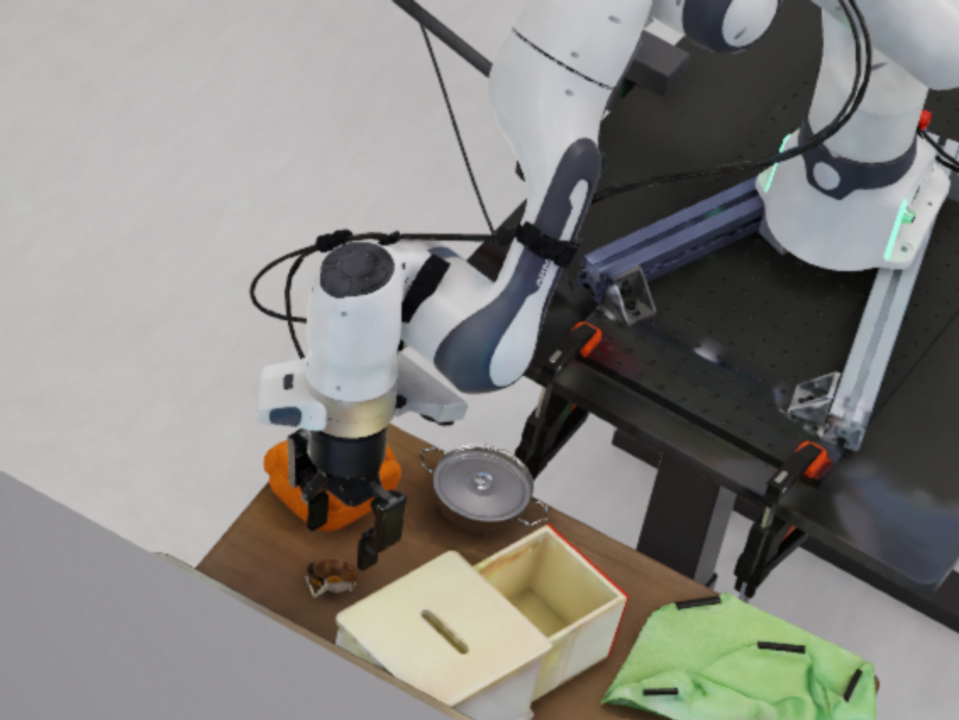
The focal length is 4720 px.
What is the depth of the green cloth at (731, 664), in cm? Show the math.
True span ≈ 24.2 cm
Edge pixels: (637, 639), (875, 704)
Apparent span = √((875 − 637)² + (704 − 639)²) = 247 px
Distance = focal length × true span ÷ apparent span = 4720 × 24.2 ÷ 247 = 462.4 cm
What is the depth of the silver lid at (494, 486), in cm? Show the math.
True span ≈ 9.7 cm
Edge pixels: (433, 486), (528, 486)
Apparent span = 528 − 433 = 95 px
Distance = focal length × true span ÷ apparent span = 4720 × 9.7 ÷ 95 = 481.9 cm
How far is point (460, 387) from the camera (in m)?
4.40
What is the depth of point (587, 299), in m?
4.87
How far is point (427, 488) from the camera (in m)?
4.73
